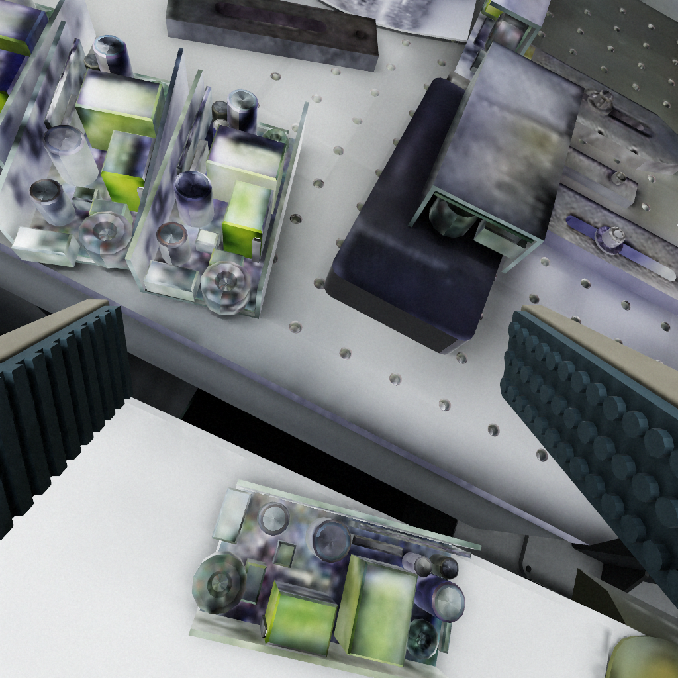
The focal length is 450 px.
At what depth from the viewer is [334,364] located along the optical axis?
198 millimetres

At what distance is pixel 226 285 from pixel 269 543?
4.21 inches

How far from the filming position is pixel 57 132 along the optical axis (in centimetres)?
17.8

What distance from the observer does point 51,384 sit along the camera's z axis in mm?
66

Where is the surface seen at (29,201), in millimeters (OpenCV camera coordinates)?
(-126, -56, 182)

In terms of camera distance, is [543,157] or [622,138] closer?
[543,157]

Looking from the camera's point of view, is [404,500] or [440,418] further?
[404,500]

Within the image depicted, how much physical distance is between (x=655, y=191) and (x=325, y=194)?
0.214 metres

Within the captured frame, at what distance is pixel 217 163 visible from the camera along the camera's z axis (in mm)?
184

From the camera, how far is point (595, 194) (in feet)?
0.879

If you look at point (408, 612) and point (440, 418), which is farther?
point (440, 418)

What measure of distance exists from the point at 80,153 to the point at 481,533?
2.235ft

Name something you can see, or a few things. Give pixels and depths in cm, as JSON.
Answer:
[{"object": "dark slotted bar", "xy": [357, 40], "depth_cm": 25.4}, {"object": "electronic module", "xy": [260, 583], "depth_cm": 16.6}]

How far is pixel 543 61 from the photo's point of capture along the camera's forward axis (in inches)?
11.25

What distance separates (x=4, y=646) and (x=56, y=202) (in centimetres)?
16.4

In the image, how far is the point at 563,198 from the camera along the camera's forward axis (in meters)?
0.247

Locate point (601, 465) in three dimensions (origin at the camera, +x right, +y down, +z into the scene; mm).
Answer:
(36, 17, 61)

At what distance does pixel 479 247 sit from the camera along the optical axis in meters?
0.211
